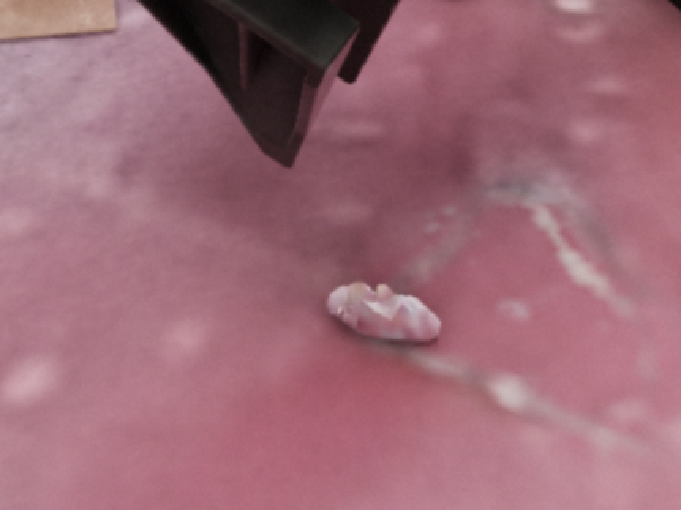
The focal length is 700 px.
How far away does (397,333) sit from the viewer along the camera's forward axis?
0.787 ft

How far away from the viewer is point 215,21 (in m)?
0.204

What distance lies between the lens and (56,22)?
0.390 metres

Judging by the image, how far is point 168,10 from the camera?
20.3 centimetres

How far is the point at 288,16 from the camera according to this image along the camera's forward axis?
0.175m

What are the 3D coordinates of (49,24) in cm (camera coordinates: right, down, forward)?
(-15.7, -12.5, 38.9)

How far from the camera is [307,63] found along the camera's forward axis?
17.4 centimetres

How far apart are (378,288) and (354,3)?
0.101m

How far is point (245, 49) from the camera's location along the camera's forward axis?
191 mm

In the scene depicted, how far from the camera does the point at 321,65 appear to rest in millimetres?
173

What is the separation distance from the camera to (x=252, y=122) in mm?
236

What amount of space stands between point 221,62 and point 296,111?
2.7 cm

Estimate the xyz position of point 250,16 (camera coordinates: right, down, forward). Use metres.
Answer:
(-0.022, -0.058, 0.172)

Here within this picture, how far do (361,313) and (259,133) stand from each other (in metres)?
0.070

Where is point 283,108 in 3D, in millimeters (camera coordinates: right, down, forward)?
(-18, -46, 221)
